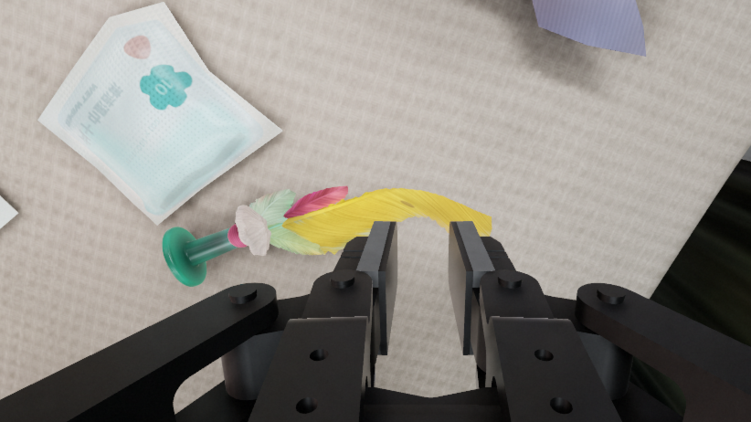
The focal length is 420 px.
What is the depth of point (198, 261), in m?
0.241
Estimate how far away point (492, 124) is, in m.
0.243
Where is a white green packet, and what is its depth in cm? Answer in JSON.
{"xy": [173, 137], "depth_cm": 23.0}
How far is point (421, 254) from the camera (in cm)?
26.7
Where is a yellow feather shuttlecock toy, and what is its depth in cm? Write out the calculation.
Position in the image: (311, 230)
Edges: (162, 251), (454, 201)
Size in the image = sqrt((454 - 162)^2 + (251 - 201)^2) = 296 px
Physical size ≈ 16.6 cm
Distance from the camera = focal length * physical size / size in the image = 420 * 16.6 / 296 = 23.6 cm
